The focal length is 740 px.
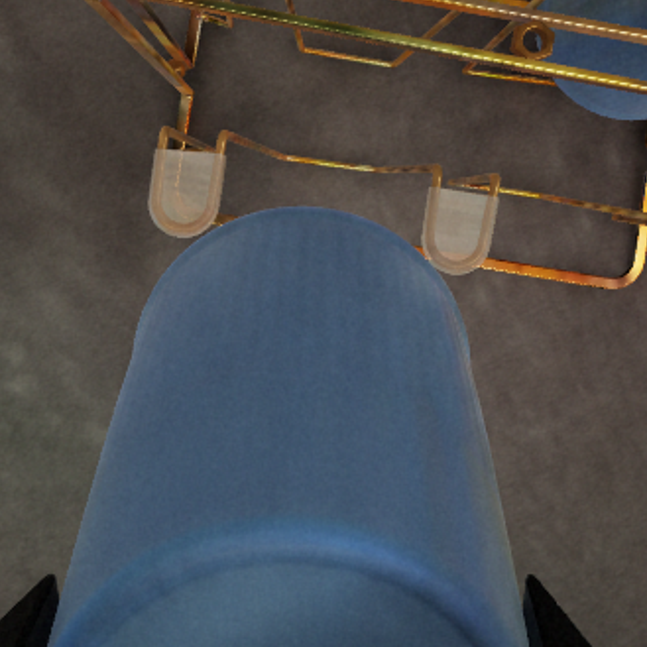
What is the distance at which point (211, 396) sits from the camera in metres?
0.107

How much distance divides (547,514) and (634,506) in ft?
0.138

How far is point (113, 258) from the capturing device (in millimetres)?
353

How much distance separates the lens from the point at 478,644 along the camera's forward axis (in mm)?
86

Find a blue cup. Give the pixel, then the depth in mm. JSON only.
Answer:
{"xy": [345, 604], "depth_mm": 85}

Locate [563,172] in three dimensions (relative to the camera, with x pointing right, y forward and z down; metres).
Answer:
(0.116, 0.351, -0.075)

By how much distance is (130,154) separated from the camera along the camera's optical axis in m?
0.344

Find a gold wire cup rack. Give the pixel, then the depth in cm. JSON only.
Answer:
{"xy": [185, 199], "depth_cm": 20.9}

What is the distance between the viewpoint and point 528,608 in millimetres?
107

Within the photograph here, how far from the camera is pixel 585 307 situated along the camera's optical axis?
0.364m

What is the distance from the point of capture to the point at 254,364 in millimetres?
111

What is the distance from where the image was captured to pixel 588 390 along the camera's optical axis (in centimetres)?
37.2

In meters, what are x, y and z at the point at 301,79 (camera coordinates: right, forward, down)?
(-0.010, 0.339, -0.118)

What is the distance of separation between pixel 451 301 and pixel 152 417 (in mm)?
91
